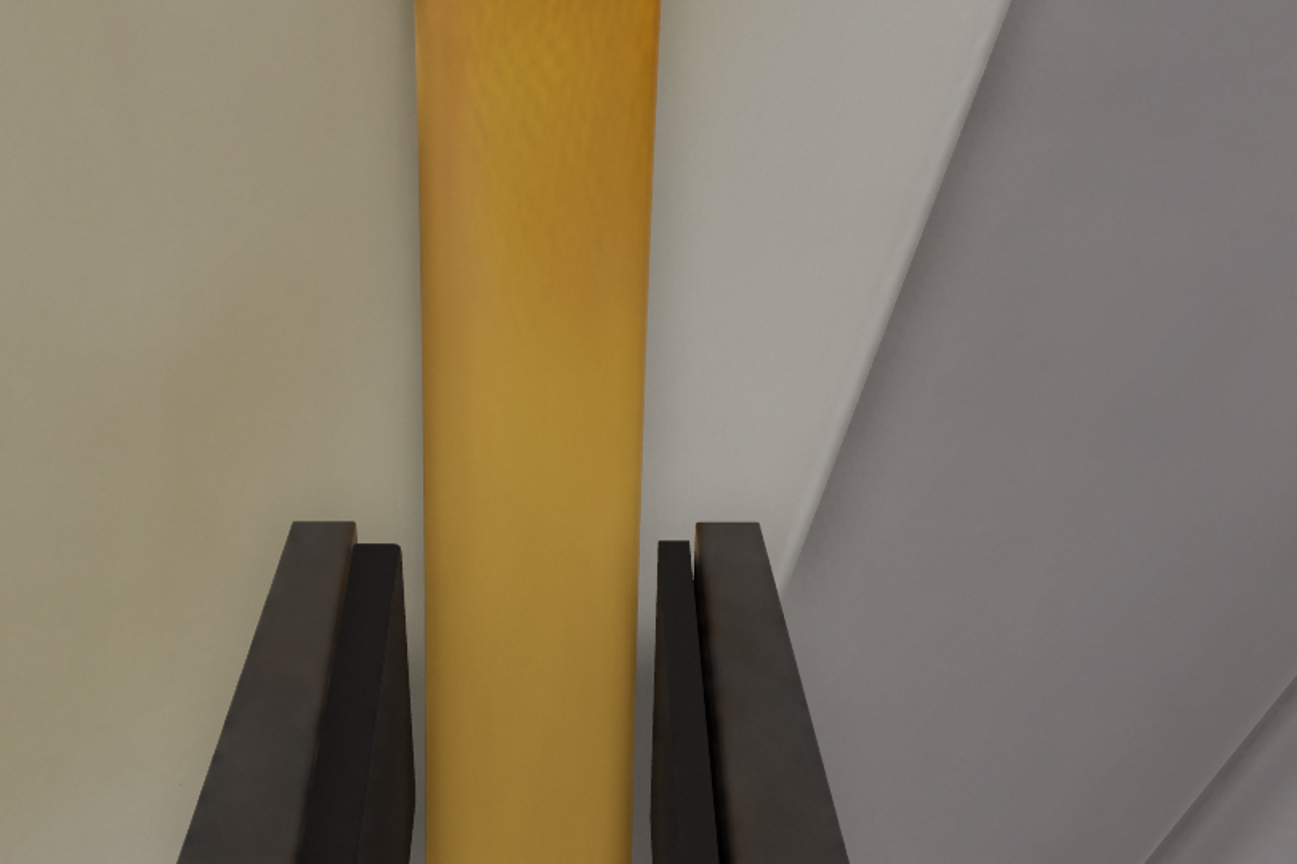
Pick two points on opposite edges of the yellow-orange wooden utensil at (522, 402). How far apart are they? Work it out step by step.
Physical span ≈ 1.5 cm
Edge pixels: (421, 402), (644, 402)
Apparent span = 644 - 421 = 223 px
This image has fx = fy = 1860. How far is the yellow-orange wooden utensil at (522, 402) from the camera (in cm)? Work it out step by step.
Distance = focal length * physical span / apparent span = 1860 * 1.5 / 223 = 12.5 cm
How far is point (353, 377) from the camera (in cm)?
16.4
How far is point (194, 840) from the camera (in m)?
0.096
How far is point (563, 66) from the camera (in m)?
0.127
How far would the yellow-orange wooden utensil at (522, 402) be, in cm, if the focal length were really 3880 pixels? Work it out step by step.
Distance = focal length * physical span / apparent span = 3880 * 1.5 / 223 = 26.1 cm
